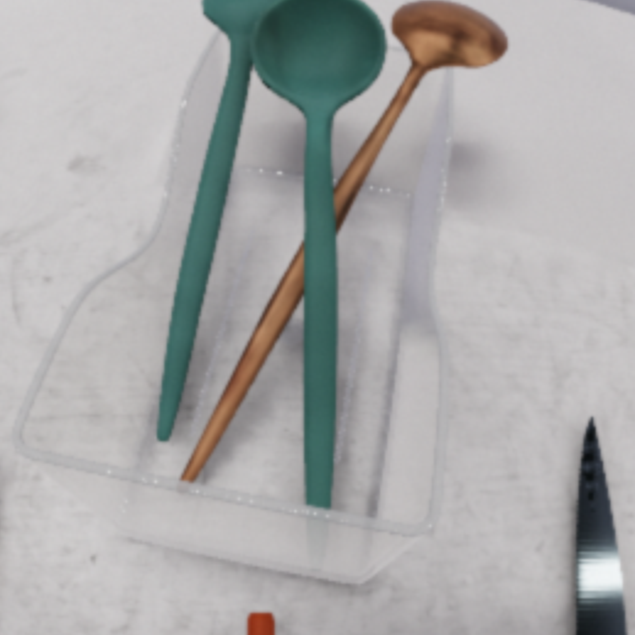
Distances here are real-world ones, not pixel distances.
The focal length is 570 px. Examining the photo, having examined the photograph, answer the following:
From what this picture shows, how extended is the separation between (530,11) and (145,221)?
0.341 m

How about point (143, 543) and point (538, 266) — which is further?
point (538, 266)

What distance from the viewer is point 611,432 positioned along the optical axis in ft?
0.580

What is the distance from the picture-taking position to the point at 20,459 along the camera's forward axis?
15.6 centimetres

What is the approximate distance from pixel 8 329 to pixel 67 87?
162 mm

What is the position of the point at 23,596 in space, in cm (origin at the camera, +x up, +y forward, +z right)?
(-7.7, 13.2, -8.5)

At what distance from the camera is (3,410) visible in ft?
0.543

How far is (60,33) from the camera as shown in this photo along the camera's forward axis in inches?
12.43

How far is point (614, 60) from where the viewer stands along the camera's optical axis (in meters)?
0.345

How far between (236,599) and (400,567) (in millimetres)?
47

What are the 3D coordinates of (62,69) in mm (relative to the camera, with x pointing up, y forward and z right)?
(150, 286, -140)

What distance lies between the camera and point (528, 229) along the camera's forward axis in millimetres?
228

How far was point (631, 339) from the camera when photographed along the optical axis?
0.201 metres

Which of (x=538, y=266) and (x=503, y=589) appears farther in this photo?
(x=538, y=266)

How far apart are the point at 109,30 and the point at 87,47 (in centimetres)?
2.3

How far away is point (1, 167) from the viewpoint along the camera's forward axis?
0.236 m

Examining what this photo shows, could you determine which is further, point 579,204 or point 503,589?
point 579,204
